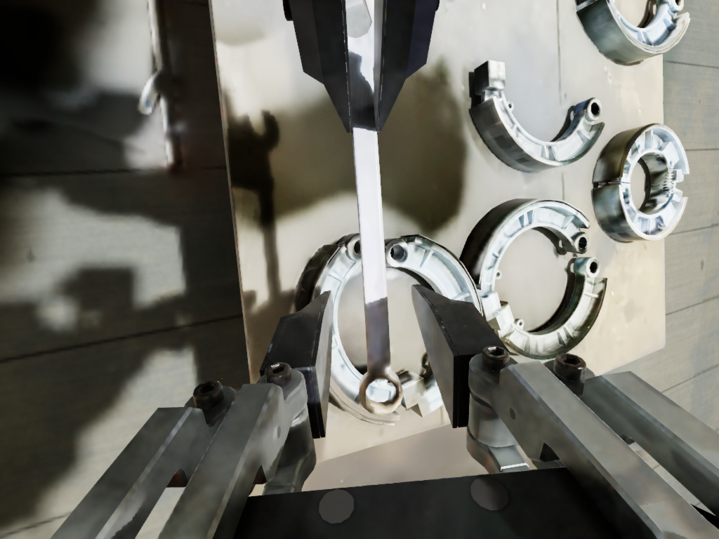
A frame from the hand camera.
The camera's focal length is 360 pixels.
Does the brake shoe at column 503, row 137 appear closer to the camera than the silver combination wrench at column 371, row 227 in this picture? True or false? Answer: False.
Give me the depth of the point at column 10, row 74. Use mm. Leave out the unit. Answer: 349
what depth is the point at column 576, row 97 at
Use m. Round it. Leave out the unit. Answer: 0.32
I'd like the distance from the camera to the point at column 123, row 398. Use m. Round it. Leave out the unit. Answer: 0.40
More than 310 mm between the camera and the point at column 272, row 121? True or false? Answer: False.
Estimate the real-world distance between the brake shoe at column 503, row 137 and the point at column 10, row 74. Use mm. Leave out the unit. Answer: 464
